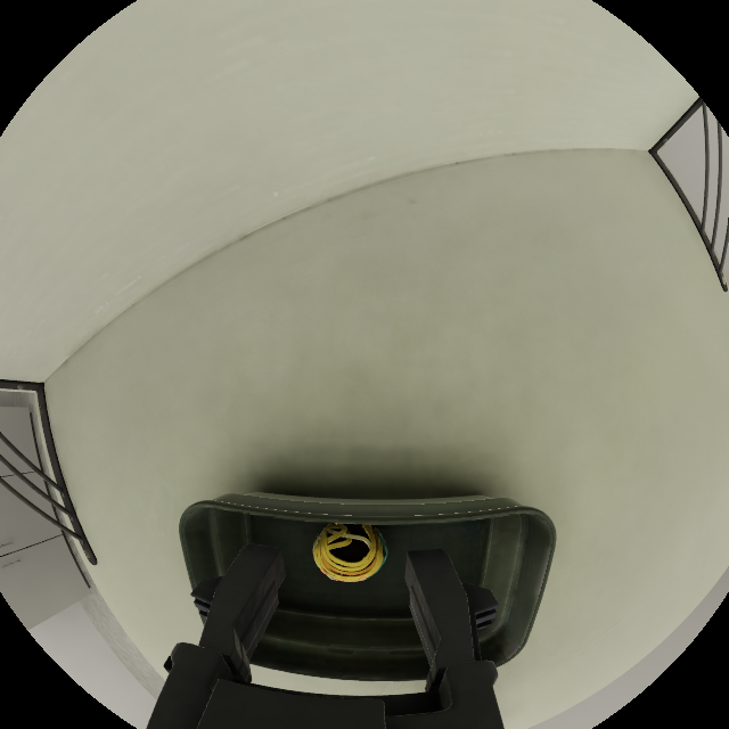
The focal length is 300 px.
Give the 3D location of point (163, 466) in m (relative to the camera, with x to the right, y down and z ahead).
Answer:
(-0.134, 0.068, 0.157)

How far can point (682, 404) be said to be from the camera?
138 mm

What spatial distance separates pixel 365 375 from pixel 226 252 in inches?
4.72

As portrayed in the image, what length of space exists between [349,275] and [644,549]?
12.30 inches

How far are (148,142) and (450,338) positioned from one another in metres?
0.174

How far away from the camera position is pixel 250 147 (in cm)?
10.4

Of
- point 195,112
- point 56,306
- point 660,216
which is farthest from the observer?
point 660,216

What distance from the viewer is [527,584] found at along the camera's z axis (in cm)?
10.1

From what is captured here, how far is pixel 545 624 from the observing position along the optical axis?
0.129 meters

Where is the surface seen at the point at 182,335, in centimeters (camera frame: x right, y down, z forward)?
(-11.6, -1.9, 16.4)

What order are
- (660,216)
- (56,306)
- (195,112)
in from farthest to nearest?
(660,216) → (56,306) → (195,112)

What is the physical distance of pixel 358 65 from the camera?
7.8 centimetres

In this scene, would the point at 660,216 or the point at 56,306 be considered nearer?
the point at 56,306

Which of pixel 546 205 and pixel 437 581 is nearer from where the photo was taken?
pixel 437 581

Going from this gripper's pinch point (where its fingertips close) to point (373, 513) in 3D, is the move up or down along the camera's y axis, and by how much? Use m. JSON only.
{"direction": "up", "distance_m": 0.029}

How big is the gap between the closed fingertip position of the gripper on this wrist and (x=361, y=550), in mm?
16

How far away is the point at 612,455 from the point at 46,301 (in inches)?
14.97

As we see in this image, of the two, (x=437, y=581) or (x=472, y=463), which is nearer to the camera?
(x=437, y=581)

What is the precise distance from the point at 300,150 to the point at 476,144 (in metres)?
0.118

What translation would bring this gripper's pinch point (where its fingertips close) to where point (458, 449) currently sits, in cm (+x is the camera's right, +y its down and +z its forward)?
(5.9, -4.4, 4.2)

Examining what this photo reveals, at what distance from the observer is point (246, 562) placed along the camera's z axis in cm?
9.2

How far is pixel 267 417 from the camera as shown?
0.156 metres

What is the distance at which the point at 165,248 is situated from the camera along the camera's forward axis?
0.460 feet

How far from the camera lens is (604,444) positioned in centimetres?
14.2

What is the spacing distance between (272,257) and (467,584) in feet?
0.641

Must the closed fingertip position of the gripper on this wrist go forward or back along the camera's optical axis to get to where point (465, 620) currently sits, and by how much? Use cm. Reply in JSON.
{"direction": "back", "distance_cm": 4.3}

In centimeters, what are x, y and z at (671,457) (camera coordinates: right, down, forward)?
(24.3, 7.4, 13.5)
